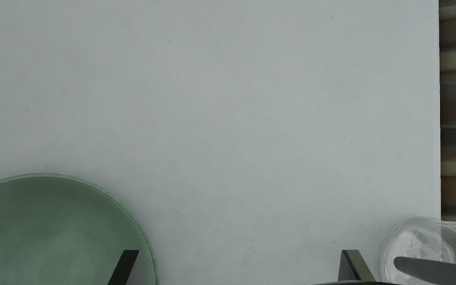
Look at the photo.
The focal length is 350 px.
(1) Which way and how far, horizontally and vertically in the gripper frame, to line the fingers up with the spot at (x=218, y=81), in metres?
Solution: left: 0.014 m, then up: 0.052 m
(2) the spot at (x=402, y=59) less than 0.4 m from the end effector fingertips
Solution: yes
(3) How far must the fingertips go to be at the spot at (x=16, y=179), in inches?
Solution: 5.9 in
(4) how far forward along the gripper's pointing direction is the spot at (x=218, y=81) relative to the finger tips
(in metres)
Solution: 0.190 m
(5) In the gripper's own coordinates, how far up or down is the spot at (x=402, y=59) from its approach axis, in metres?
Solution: up: 0.068 m
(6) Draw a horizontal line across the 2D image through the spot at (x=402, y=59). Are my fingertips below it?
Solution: yes
